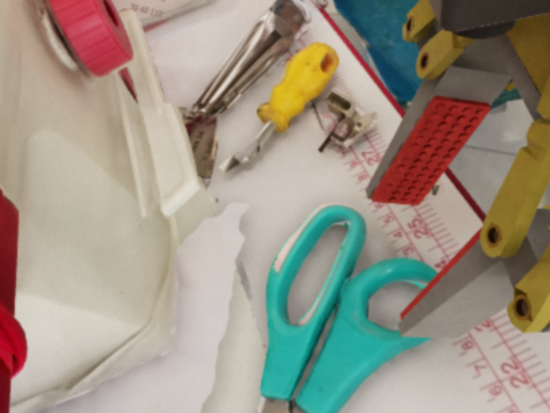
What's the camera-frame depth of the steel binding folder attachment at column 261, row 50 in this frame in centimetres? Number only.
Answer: 33.9
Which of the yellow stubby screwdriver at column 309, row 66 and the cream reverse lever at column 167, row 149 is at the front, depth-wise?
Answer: cream reverse lever
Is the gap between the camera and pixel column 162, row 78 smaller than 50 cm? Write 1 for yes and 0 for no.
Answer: 1
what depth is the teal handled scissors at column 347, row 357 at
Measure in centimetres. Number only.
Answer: 22.6
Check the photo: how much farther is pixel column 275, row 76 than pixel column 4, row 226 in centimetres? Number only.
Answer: 20.8
